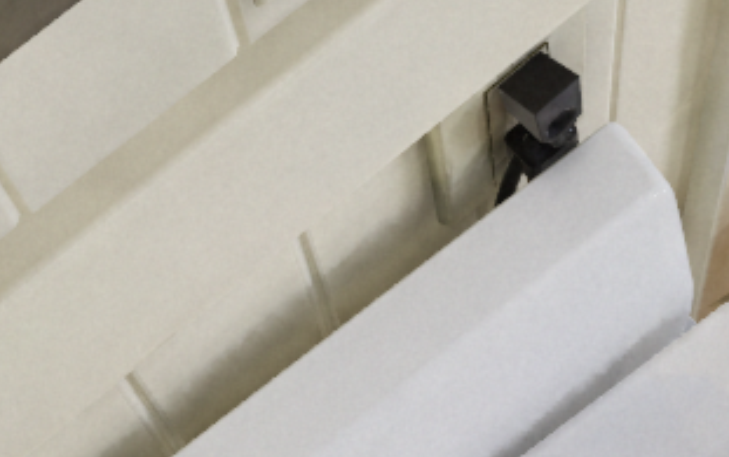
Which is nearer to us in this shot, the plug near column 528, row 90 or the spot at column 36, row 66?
The spot at column 36, row 66.
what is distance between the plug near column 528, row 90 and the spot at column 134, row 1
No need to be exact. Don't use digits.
Twenty-two centimetres.
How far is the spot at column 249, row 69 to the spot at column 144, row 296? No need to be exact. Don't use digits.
Nine centimetres.
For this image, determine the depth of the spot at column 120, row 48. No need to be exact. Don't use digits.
Forty-five centimetres.
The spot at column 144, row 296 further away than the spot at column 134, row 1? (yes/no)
Yes.
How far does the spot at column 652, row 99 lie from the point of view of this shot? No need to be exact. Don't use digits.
Seventy-nine centimetres.
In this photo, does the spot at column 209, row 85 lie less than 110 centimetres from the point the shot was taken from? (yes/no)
Yes.
